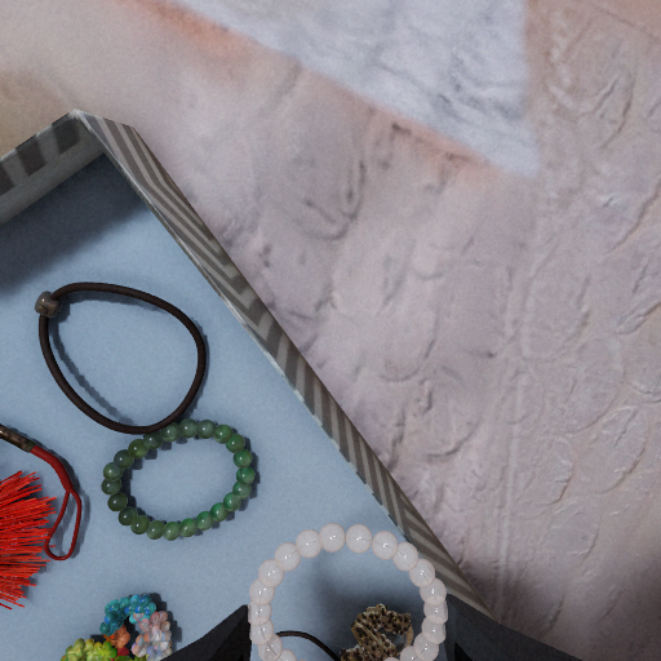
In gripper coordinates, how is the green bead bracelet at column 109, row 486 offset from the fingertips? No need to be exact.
4 inches left; 1 inch up; 2 inches forward.
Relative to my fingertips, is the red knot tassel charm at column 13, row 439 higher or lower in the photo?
The red knot tassel charm at column 13, row 439 is higher in the photo.
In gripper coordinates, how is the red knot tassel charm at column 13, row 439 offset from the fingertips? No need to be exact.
5 inches left; 2 inches up; 2 inches forward.
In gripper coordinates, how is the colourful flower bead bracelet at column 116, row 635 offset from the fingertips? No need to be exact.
4 inches left; 2 inches down; 3 inches forward.
